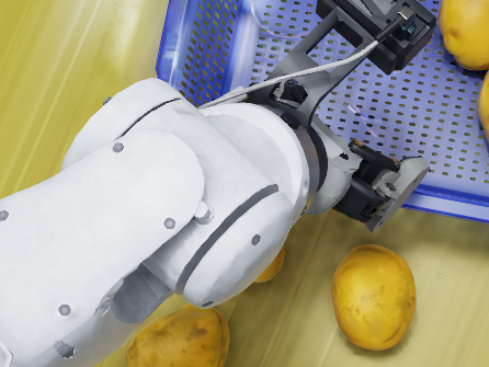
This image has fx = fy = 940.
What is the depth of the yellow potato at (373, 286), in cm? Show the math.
Physical span ≈ 8.8 cm
Opposite edges: (373, 244), (373, 350)
Span in pixels = 350 - 244 = 106 px
Depth = focal length * physical span / span in pixels = 940 * 8.8 / 106 = 78.0 cm
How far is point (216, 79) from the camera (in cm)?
79.7
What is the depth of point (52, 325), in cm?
42.4
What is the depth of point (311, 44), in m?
0.55
